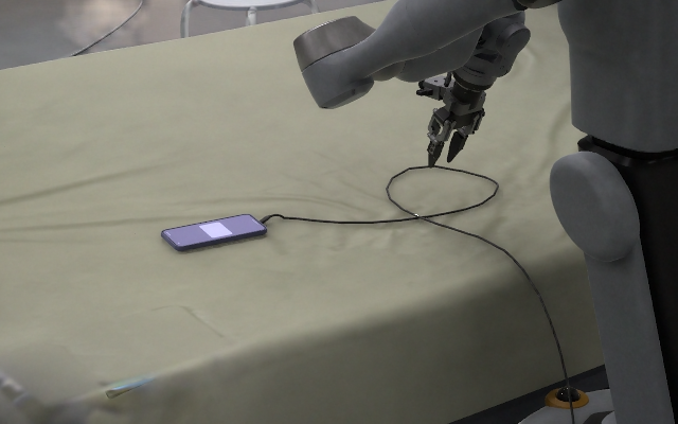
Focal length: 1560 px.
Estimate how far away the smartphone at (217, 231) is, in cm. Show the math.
True size ≈ 16.9 cm
Opposite edges: (167, 241), (261, 223)
Size in the image = √((261 − 167)² + (241 − 223)²) = 96 px
Depth = focal length × true size / size in the image = 1560 × 16.9 / 96 = 274.6 cm
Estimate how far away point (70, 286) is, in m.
2.453
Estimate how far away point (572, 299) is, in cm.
259.9
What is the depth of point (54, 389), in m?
2.143
